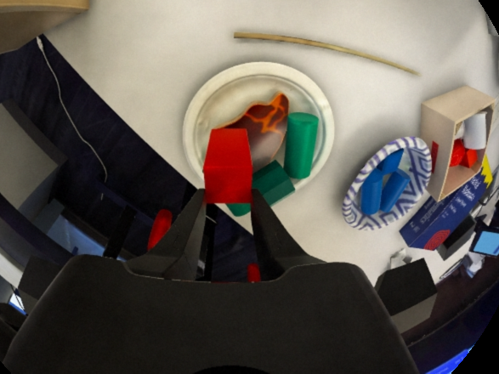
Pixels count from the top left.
The along-axis distance from the fingertips to the green cylinder near (297, 164) works out to fifty-six millimetres.
With the gripper as reference, the green cylinder near (297, 164) sits to the right.
